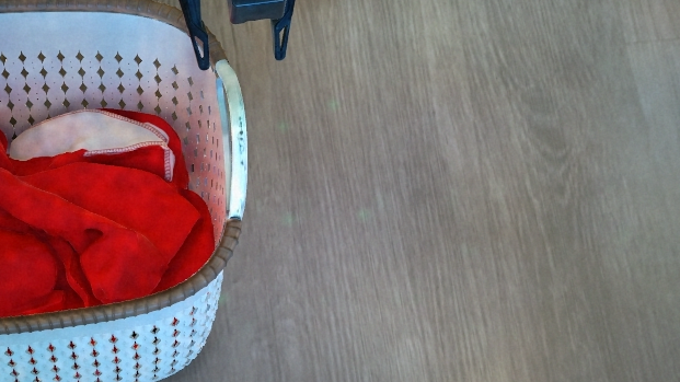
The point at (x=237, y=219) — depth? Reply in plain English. The image puts the point at (x=237, y=219) at a depth of 1.31 metres.
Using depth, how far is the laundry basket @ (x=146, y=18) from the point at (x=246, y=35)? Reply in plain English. The straight-line distance between the laundry basket @ (x=146, y=18) and the point at (x=246, y=35) is 0.18 metres.
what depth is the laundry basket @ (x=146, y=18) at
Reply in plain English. From where the picture was taken, the laundry basket @ (x=146, y=18) is about 1.40 metres away.
